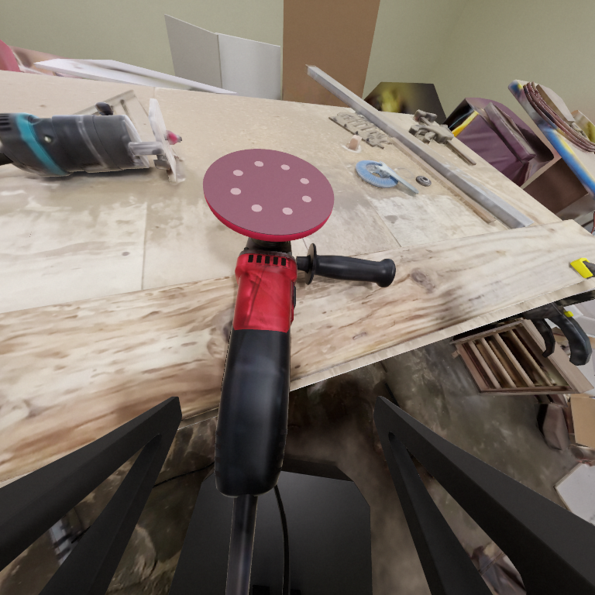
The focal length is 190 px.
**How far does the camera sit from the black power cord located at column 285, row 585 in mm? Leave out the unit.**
170

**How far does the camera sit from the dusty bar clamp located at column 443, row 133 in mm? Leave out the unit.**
636

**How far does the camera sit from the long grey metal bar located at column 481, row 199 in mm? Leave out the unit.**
471

